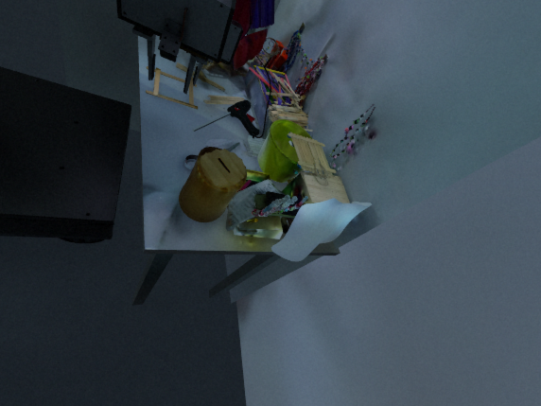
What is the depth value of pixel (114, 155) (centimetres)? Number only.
78.7
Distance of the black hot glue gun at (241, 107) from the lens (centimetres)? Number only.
67.6
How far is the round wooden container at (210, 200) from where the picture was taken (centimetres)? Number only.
40.1
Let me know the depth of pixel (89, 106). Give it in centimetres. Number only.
82.9
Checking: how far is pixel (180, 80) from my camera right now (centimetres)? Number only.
62.8
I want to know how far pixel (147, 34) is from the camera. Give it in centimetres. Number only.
37.4
